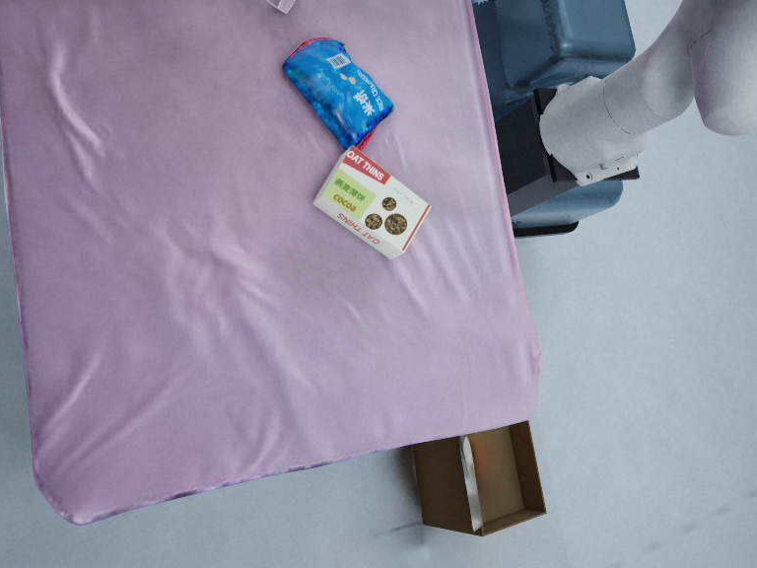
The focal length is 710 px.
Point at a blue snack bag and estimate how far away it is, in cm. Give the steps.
Location: (325, 90)
Opposite edges: (300, 43), (374, 133)
Span in the image = sqrt((374 - 300)^2 + (133 - 43)^2) = 117 px
Actual span: about 16.5 cm
Depth = focal length * actual span / span in the image = 710 * 16.5 / 117 = 100.1 cm
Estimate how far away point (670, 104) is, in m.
1.051
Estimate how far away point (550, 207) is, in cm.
171.0
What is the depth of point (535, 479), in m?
1.665
